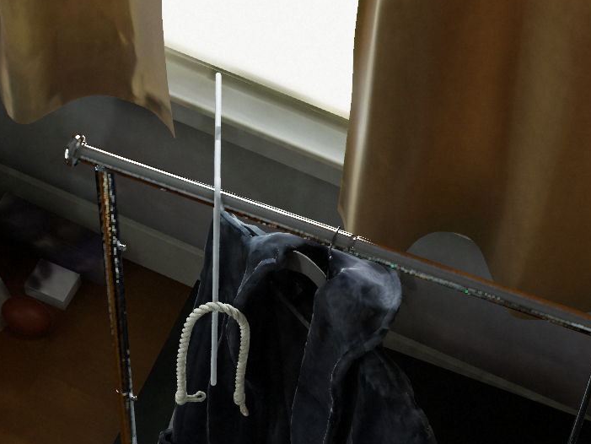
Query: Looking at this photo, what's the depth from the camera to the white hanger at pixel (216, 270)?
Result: 6.6 feet
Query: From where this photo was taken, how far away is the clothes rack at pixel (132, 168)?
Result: 6.3 feet
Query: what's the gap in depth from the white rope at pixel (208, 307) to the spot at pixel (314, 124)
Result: 3.3 feet
